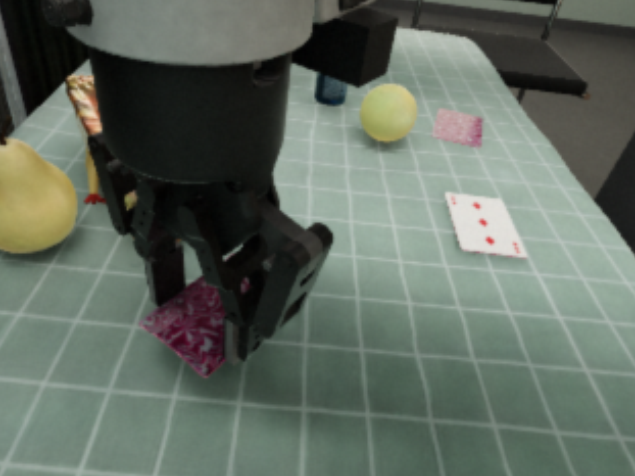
Tell me if the yellow ball at pixel (378, 107) would slide into a 4 cm opening without touching the sides. Return JSON.
Answer:
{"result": false}
Guess how far the playing card at pixel (497, 233) is from the lens. Give it in cm. Return JSON.
Answer:
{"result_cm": 43.3}
Estimate the distance between the camera and the yellow ball at pixel (378, 107). Give it in cm. Return JSON.
Answer:
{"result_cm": 51.4}
